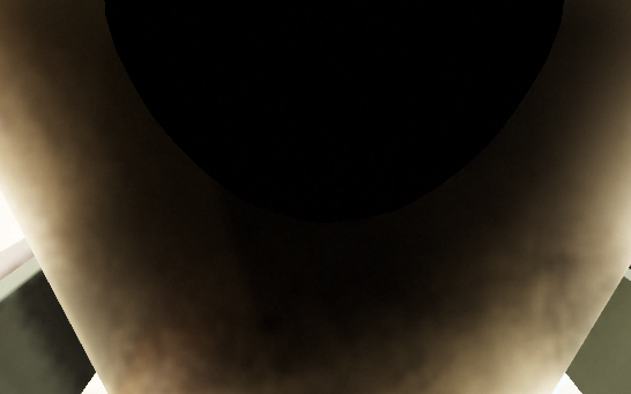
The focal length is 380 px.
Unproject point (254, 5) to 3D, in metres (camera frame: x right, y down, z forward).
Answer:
(-0.012, -0.038, 0.077)

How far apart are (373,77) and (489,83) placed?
0.024 meters

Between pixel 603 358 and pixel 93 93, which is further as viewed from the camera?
pixel 603 358

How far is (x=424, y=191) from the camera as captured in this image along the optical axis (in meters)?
0.092

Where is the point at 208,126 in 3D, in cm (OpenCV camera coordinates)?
(-2.3, -1.5, 8.3)

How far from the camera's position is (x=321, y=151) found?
9.6cm

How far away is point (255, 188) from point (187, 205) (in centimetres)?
7.9

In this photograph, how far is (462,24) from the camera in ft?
0.235

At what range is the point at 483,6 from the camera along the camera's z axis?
68 mm

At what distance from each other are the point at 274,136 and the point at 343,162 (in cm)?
1.9

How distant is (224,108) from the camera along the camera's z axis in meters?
0.083

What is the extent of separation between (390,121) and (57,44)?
7.9 cm

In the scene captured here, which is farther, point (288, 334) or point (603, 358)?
point (603, 358)

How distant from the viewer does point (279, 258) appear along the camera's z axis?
0.019 m

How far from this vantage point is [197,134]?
81 millimetres

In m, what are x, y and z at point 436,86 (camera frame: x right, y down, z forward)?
(0.025, -0.023, 0.080)

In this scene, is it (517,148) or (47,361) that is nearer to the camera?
(517,148)

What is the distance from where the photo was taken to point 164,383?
0.095ft

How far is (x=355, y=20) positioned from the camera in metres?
0.080
